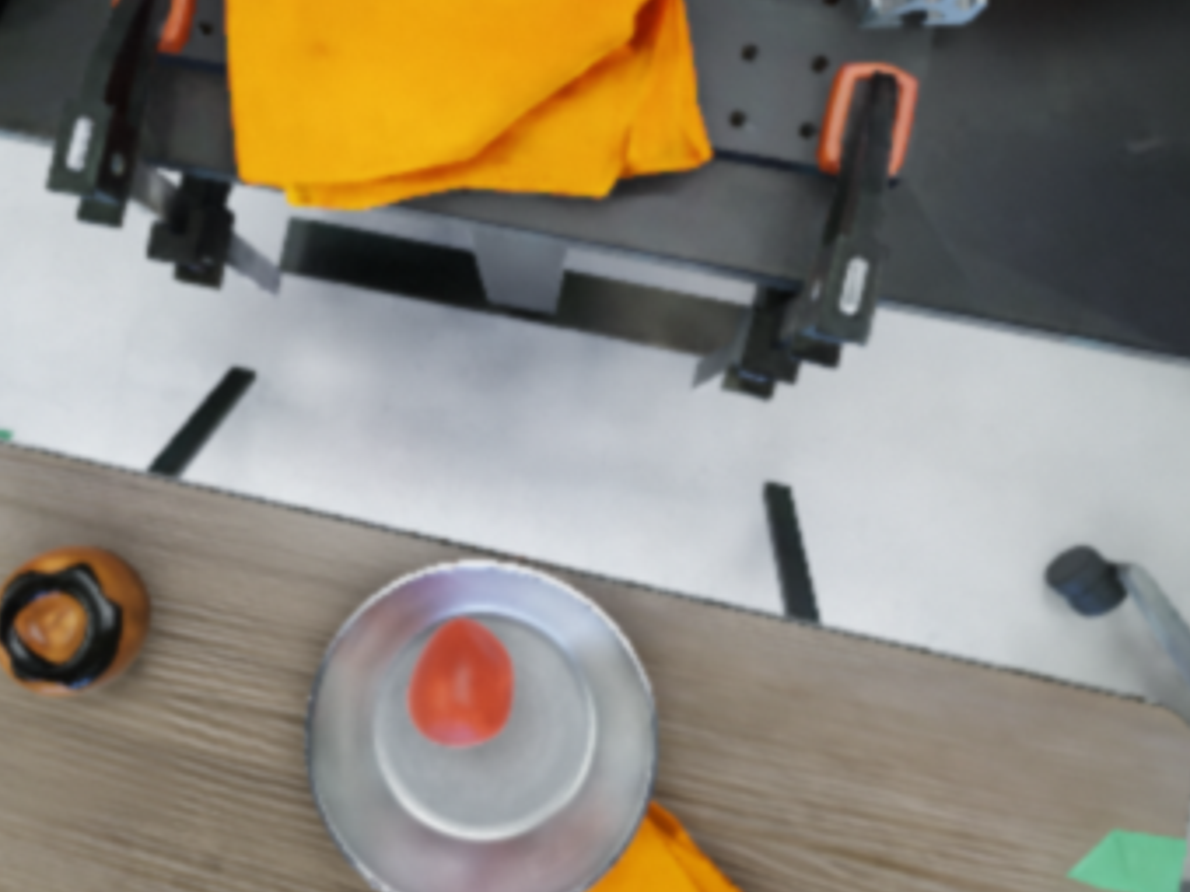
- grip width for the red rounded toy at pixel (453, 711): 4.0 cm
